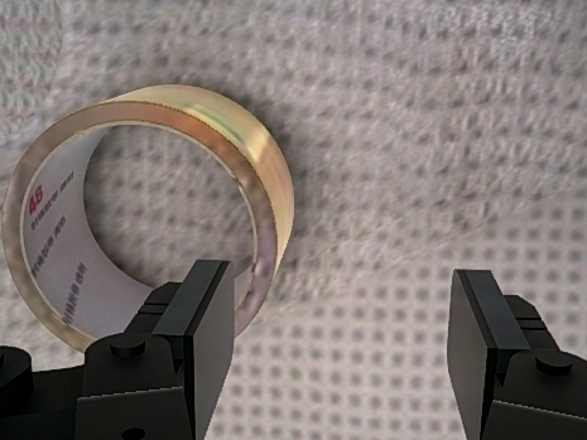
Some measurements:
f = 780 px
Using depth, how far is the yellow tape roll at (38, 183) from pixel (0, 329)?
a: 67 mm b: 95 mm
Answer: b
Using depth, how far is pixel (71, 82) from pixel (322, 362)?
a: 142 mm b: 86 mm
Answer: a
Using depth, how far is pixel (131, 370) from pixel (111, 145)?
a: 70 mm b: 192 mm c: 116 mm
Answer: b
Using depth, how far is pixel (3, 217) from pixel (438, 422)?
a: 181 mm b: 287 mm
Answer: a
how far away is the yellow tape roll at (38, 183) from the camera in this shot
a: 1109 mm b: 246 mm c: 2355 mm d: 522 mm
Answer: b
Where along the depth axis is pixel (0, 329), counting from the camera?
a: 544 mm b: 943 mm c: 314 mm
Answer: c
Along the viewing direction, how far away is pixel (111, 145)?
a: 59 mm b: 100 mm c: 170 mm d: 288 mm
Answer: d
